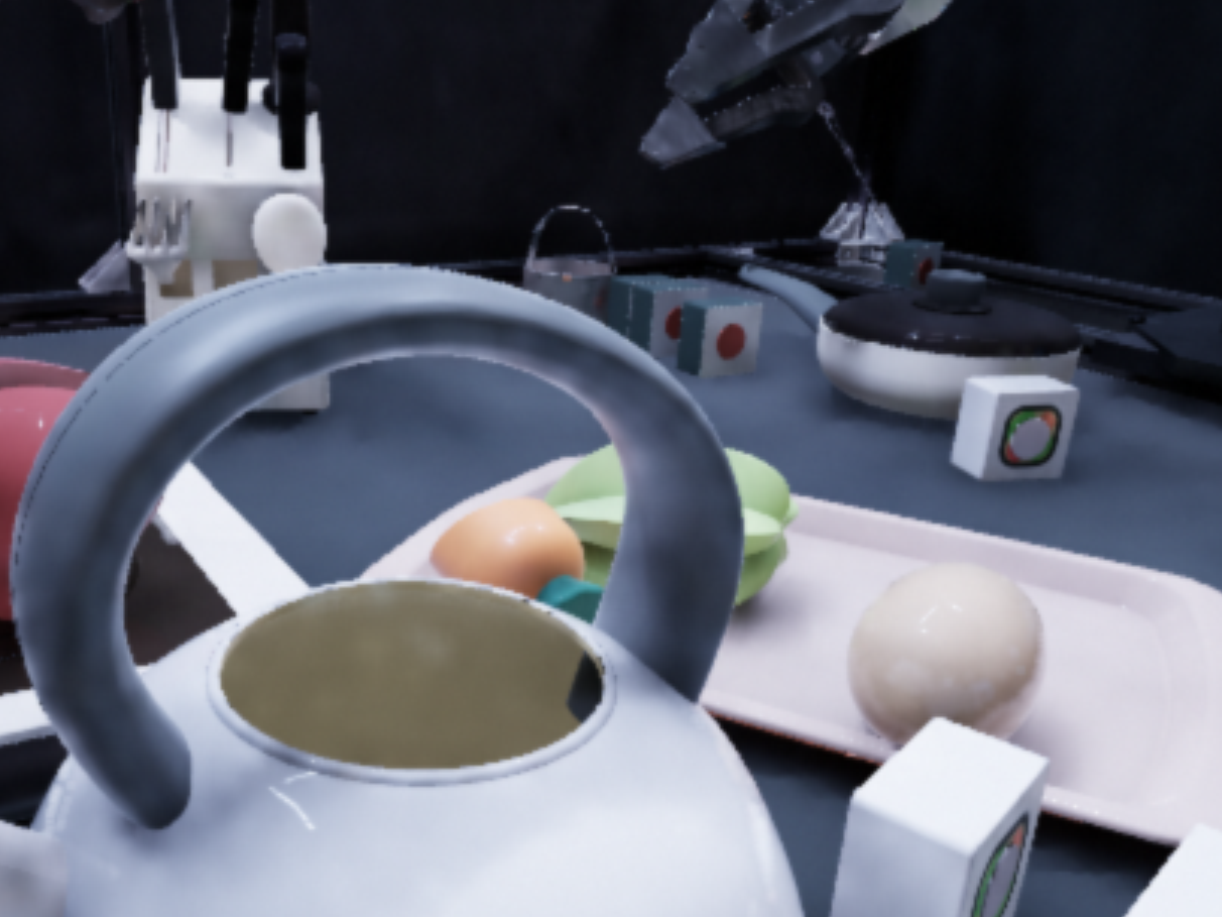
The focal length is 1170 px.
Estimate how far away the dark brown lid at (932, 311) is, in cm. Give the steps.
Real span ≈ 10.4 cm
Opposite edges: (832, 305), (1067, 319)
Apparent span = sqrt((1067 - 832)^2 + (319 - 305)^2) = 235 px
Distance from the camera = focal length * real span / apparent span = 1170 * 10.4 / 235 = 51.8 cm
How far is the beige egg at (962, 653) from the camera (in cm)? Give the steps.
Real span ≈ 4.1 cm
Opposite edges: (846, 653), (1045, 653)
Apparent span = 1045 - 846 = 199 px
Distance from the camera = focal length * real span / apparent span = 1170 * 4.1 / 199 = 24.1 cm
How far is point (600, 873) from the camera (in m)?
0.135
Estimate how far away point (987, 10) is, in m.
0.859
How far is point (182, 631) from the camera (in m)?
0.247
